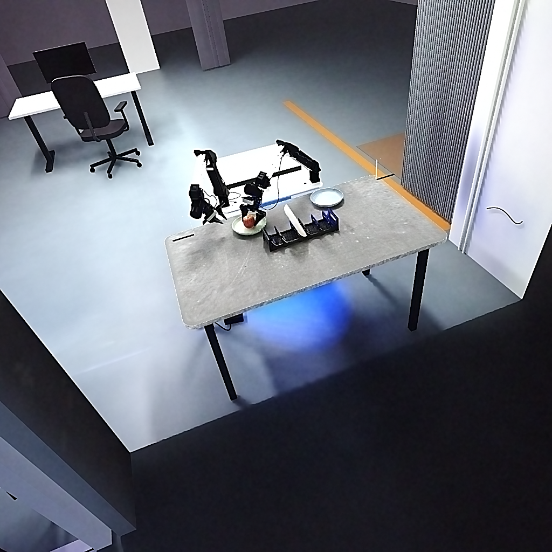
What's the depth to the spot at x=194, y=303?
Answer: 1.91 m
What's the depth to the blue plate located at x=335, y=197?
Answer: 2.44 m
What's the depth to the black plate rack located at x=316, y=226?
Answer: 2.24 m
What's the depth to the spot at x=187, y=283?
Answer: 2.03 m
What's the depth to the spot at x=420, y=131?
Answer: 3.27 m
